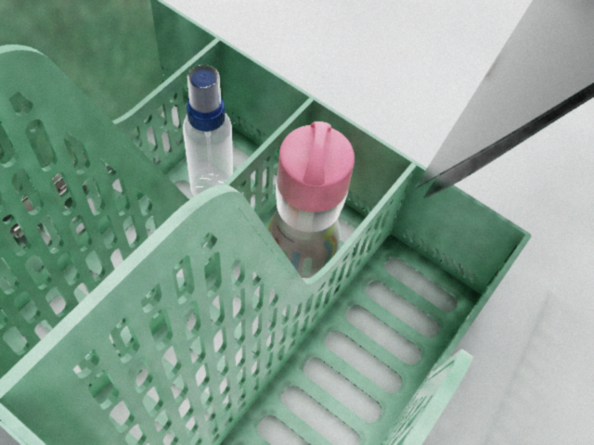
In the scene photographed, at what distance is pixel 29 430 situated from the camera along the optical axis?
5.74 inches

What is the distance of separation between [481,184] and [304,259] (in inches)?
6.81

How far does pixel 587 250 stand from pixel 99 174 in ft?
1.230

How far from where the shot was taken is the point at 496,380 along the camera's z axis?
1.473 feet

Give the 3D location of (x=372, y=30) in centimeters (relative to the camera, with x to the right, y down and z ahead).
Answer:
(6.7, -17.2, 60.1)

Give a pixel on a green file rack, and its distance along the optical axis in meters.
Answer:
[148,263], 0.173 meters

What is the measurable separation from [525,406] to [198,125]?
0.916ft

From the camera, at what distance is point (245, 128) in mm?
524

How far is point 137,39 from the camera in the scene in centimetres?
45.0

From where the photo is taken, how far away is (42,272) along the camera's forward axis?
0.442m

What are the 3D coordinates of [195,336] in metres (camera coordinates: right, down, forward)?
(-0.037, 0.041, 0.243)

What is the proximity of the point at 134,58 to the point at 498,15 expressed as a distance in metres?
0.347

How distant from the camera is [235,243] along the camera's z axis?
220 millimetres

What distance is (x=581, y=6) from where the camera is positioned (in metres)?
0.247

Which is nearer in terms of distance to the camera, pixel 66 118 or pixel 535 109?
pixel 535 109

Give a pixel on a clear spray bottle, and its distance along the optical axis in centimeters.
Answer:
[202, 171], 45.6 centimeters

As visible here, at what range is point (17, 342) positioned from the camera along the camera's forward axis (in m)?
0.436

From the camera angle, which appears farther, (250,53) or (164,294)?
(250,53)

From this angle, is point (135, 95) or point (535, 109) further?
point (135, 95)
